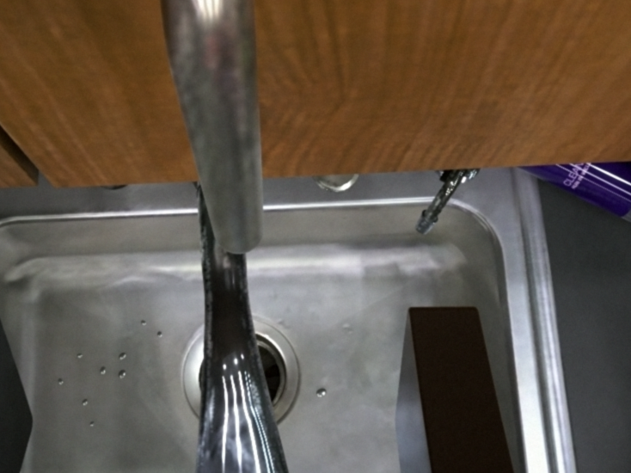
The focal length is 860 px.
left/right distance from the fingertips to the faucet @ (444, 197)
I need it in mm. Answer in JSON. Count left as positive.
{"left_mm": -98}
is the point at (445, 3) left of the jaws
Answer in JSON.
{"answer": false}
